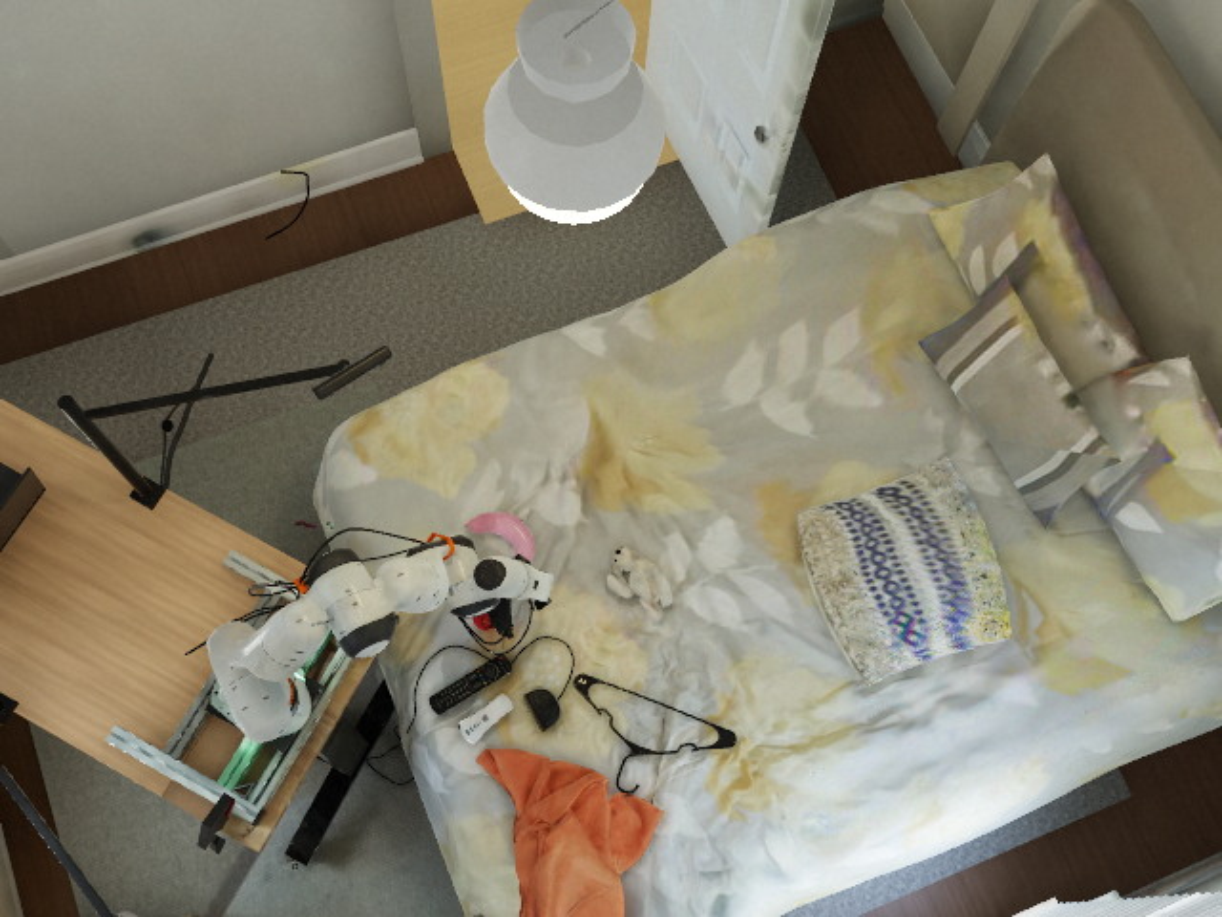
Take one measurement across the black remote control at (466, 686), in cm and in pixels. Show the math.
True span ≈ 21.3 cm
Opposite edges: (431, 708), (508, 661)
Span in the image = √((508 - 431)² + (708 - 661)²) = 90 px
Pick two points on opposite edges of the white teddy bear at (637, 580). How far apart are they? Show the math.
True span ≈ 17.7 cm
Opposite edges: (612, 563), (670, 604)
Span in the image = √((670 - 612)² + (604 - 563)²) = 71 px
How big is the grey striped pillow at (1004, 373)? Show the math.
True span ≈ 53.2 cm
Opposite edges: (964, 313), (1080, 485)
Span in the image = √((1080 - 964)² + (485 - 313)²) = 207 px
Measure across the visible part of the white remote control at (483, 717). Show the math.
True span ≈ 13.8 cm
Opposite edges: (464, 735), (507, 696)
Span in the image = √((507 - 464)² + (735 - 696)²) = 58 px
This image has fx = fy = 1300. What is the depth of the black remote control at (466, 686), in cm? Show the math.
Depth = focal length · true span / span in the image = 1300 · 21.3 / 90 = 307.7 cm
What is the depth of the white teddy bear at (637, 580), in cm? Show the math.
Depth = focal length · true span / span in the image = 1300 · 17.7 / 71 = 324.1 cm
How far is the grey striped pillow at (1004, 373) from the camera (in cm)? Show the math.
Depth = focal length · true span / span in the image = 1300 · 53.2 / 207 = 334.1 cm
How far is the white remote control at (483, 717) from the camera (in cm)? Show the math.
Depth = focal length · true span / span in the image = 1300 · 13.8 / 58 = 309.3 cm
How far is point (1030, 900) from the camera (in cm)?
372.0
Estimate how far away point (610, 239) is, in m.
4.28
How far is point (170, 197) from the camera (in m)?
4.03
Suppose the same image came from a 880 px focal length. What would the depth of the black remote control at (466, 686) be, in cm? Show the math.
Depth = focal length · true span / span in the image = 880 · 21.3 / 90 = 208.3 cm
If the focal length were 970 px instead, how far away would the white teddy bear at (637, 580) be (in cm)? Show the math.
Depth = focal length · true span / span in the image = 970 · 17.7 / 71 = 241.8 cm
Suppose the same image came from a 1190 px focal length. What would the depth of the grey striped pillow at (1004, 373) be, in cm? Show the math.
Depth = focal length · true span / span in the image = 1190 · 53.2 / 207 = 305.8 cm
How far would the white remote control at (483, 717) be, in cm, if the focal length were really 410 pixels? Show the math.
Depth = focal length · true span / span in the image = 410 · 13.8 / 58 = 97.6 cm
